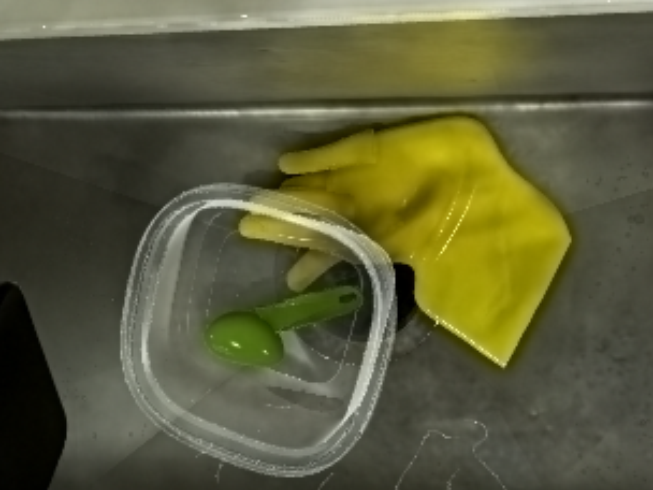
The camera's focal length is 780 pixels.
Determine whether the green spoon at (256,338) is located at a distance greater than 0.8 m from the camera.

no

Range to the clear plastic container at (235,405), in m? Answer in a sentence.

The depth of the clear plastic container at (235,405) is 0.541 m.

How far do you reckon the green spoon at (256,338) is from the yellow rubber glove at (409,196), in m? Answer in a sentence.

A string stretched from the green spoon at (256,338) to the yellow rubber glove at (409,196) would measure 0.137 m.

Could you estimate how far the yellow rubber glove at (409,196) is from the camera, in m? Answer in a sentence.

Measured from the camera, the yellow rubber glove at (409,196) is 0.500 m away.

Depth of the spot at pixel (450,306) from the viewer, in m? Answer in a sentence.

The distance from the camera to the spot at pixel (450,306) is 0.510 m.

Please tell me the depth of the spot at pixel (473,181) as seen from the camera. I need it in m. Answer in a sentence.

From the viewpoint of this photo, the spot at pixel (473,181) is 0.490 m away.

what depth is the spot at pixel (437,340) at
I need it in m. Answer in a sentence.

The spot at pixel (437,340) is at a depth of 0.520 m.

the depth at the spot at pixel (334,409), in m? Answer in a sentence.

From where the picture was taken, the spot at pixel (334,409) is about 0.542 m away.

